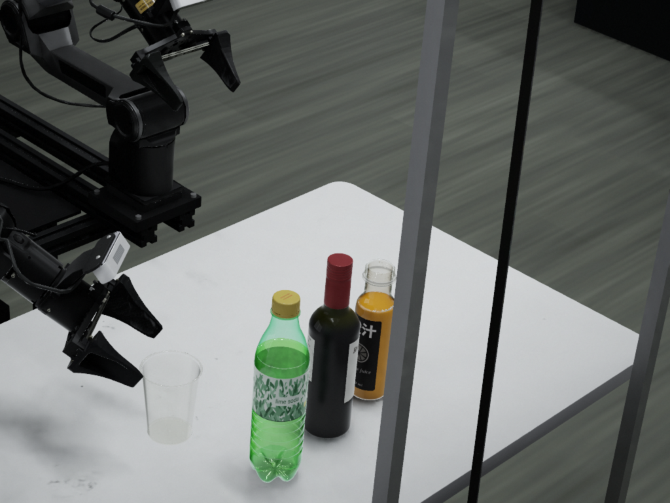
**Question:** Depth ordering question: the green soda bottle near x=284, y=413 in front of the surface at x=71, y=4 relative to the camera? Write 1 for yes and 0 for no.
**Answer:** 1

**Question:** Need depth of the transparent cup near x=171, y=371 from the camera. Use metres. Just the number.
**Answer:** 1.85

**Question:** Is the gap between the camera and the dark wine bottle near x=337, y=376 smaller than 4 meters? Write 1 for yes and 0 for no.
**Answer:** 1

**Question:** Could you work out the distance between the dark wine bottle near x=337, y=376 and the transparent cup near x=171, y=371? Use metres. Just the number.
**Answer:** 0.20

**Question:** How far is the surface at x=473, y=496 from me, looking through this camera? Use metres. Just the number.
**Answer:** 1.85

